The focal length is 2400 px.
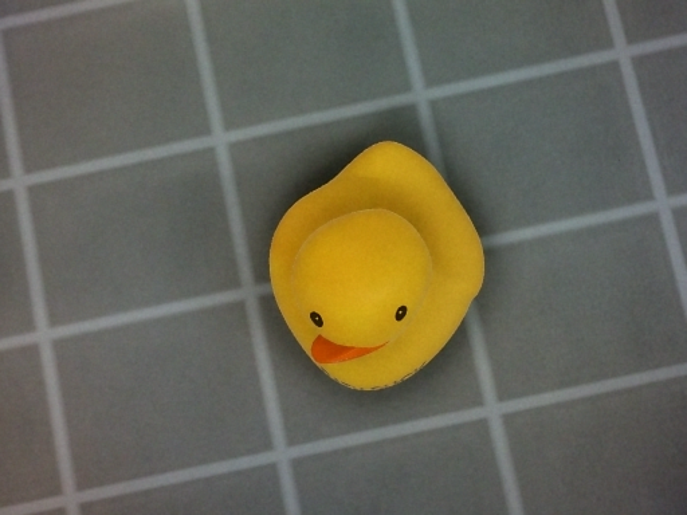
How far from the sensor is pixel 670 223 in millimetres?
540

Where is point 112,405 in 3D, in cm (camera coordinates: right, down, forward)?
(-5.2, 3.3, 53.5)

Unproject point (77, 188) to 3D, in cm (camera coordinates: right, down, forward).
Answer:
(-6.1, -1.6, 55.4)

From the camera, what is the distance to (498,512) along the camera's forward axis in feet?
1.706

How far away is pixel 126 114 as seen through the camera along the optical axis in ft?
1.836

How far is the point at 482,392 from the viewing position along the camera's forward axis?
0.530 m

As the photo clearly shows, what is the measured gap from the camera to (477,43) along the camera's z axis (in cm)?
55.9

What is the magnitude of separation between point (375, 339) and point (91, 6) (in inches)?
4.80

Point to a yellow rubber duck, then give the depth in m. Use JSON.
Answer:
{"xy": [393, 230], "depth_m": 0.505}

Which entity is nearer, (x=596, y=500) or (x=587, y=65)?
(x=596, y=500)

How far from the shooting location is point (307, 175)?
55.1 centimetres

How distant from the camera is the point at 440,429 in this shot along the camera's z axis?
528mm

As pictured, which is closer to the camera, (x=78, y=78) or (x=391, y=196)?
(x=391, y=196)

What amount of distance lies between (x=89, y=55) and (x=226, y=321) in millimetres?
75

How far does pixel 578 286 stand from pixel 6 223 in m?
0.132

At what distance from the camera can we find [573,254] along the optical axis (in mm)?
539

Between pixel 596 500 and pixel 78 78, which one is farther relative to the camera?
pixel 78 78

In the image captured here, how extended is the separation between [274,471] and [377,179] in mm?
68
